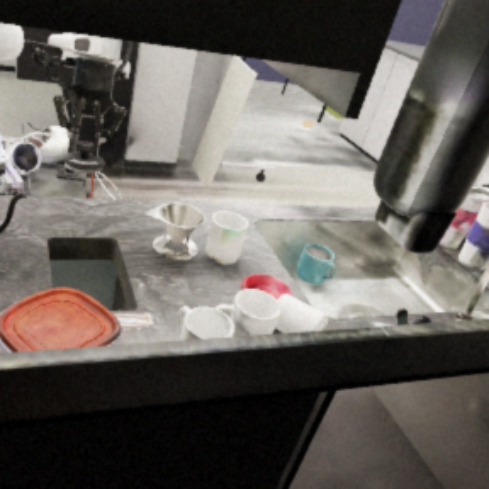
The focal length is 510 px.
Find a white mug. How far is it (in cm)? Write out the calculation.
Location: (228, 245)
Edges: (219, 262), (232, 212)
Span in the image = sqrt((232 - 219)^2 + (262 - 212)^2) = 52 px
Actual span ≈ 11.8 cm
Distance from the camera = focal length * actual span / span in the image = 510 * 11.8 / 52 = 115.7 cm
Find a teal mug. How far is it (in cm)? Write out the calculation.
Location: (316, 265)
Edges: (297, 264), (336, 264)
Span in the image = 336 - 297 = 39 px
Actual span ≈ 10.2 cm
Distance from the camera = focal length * actual span / span in the image = 510 * 10.2 / 39 = 133.4 cm
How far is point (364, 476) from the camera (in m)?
1.623
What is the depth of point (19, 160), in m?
1.512
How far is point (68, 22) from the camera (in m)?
0.438
